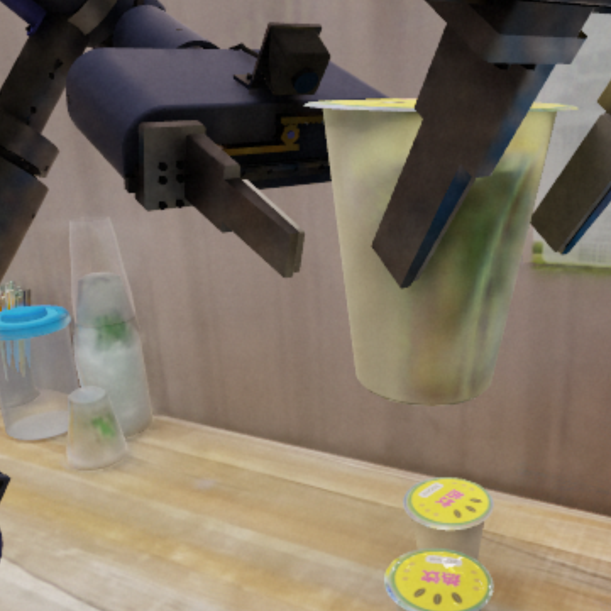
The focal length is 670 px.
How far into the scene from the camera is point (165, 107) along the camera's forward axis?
30.2cm

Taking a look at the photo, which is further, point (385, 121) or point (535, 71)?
point (385, 121)

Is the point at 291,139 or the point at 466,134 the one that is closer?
the point at 466,134

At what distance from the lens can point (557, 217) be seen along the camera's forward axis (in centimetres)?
24.2

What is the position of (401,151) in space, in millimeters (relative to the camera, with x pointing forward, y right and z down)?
(209, 30, -47)

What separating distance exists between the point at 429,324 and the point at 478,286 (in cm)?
2.1

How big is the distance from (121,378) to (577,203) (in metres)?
0.967

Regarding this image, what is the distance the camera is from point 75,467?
103.3 centimetres

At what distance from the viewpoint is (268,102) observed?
1.071 feet

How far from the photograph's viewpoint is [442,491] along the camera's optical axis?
70.3 centimetres

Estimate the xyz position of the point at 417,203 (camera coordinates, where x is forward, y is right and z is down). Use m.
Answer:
(0.194, 0.032, -0.029)

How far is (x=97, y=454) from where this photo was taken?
102.5 centimetres

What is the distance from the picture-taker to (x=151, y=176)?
0.299 m

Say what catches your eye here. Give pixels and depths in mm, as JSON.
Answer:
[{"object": "blue lidded plastic jar", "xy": [27, 400], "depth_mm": 1122}]

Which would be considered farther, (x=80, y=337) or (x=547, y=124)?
(x=80, y=337)

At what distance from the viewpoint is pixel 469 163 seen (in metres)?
0.171

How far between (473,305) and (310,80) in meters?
0.142

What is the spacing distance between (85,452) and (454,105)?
0.965m
